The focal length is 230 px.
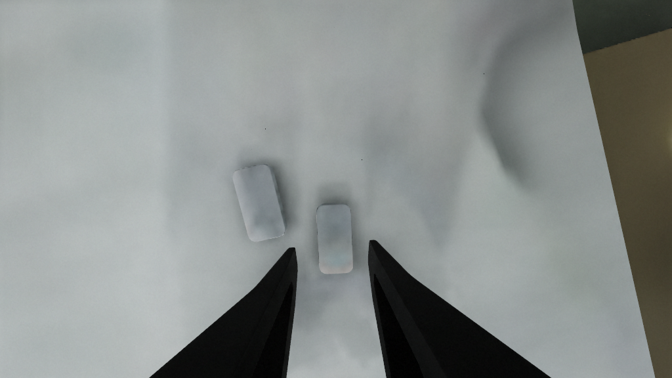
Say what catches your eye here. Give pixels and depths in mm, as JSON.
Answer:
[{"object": "small grey rectangular block", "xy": [328, 228], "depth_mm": 116}]

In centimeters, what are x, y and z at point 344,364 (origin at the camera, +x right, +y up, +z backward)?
(0.5, -9.8, -12.9)

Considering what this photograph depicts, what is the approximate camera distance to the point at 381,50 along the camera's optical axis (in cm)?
11.5

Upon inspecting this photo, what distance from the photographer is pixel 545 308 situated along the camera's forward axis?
127 mm

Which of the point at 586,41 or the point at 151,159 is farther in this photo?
the point at 586,41

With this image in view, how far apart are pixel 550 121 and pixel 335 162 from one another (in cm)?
11.2

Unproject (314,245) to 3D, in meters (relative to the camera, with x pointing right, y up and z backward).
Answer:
(-0.011, -0.030, -0.123)

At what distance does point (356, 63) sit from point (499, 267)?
13.1 centimetres

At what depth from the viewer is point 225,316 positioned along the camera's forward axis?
0.202ft

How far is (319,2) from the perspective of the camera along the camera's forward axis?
112mm

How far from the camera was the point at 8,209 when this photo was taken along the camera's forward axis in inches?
4.74

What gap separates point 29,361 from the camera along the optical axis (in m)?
0.13

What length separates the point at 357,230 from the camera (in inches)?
4.83

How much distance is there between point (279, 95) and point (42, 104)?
0.389 feet

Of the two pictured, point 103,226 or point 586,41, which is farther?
point 586,41

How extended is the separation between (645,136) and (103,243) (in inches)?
23.27

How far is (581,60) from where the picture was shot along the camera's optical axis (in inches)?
4.55
